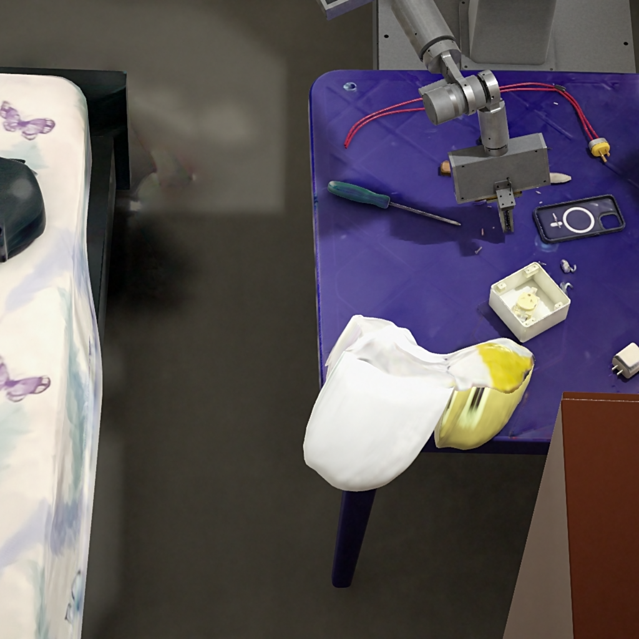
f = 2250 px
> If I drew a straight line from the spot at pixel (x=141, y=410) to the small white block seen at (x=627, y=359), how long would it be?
Approximately 1.11 m.
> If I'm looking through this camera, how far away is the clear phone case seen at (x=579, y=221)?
Approximately 4.01 m.
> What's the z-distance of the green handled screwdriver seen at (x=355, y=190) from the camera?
Approximately 4.00 m.
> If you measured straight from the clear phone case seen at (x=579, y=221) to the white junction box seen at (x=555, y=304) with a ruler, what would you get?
Approximately 0.19 m.
